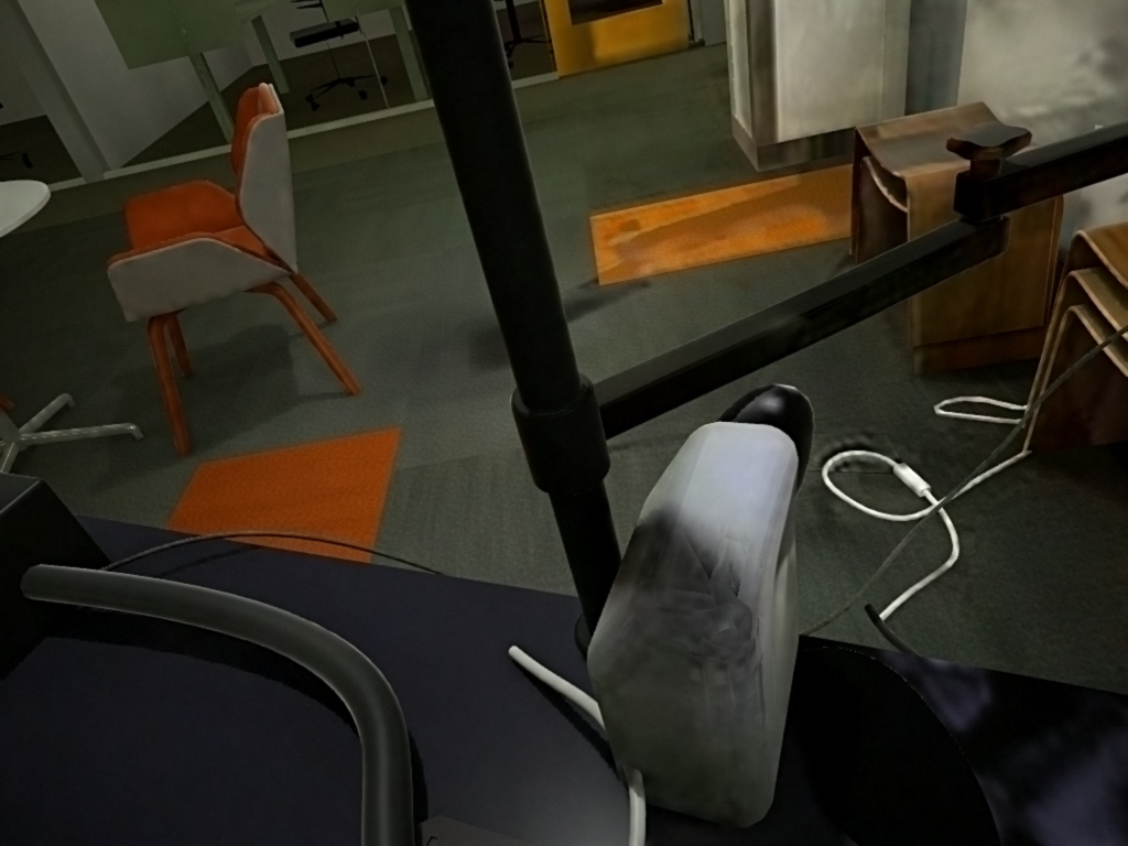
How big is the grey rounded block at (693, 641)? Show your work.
Physical span ≈ 19.6 cm
Edge pixels: (667, 808), (732, 404)
Apparent span = √((732 - 667)² + (808 - 404)²) = 409 px
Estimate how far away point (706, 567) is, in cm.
28.3
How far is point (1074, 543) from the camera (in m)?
1.44
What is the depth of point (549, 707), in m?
0.44
